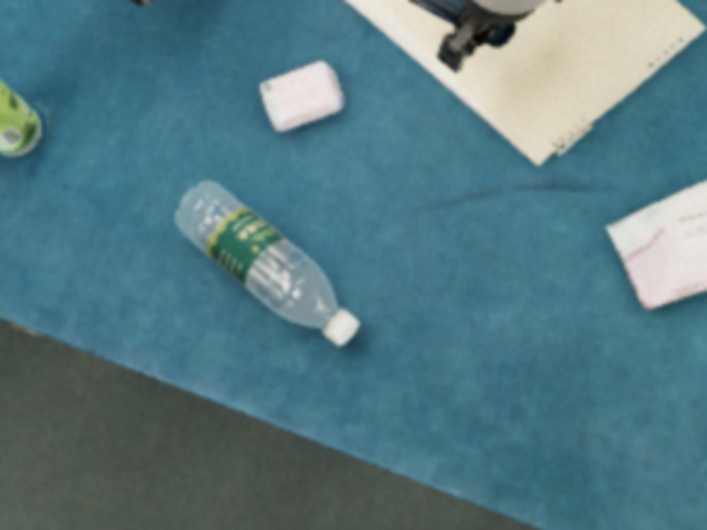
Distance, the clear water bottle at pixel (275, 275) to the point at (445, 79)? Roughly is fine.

Approximately 0.3 metres.

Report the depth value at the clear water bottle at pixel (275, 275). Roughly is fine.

Approximately 1.2 metres.

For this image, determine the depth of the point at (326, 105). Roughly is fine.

1.3 metres from the camera.

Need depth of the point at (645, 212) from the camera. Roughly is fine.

1.2 metres or so.

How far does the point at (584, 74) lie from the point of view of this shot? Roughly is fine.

About 1.3 metres.

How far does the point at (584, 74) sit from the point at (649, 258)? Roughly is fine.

0.2 metres or so.

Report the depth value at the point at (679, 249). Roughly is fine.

1.2 metres from the camera.

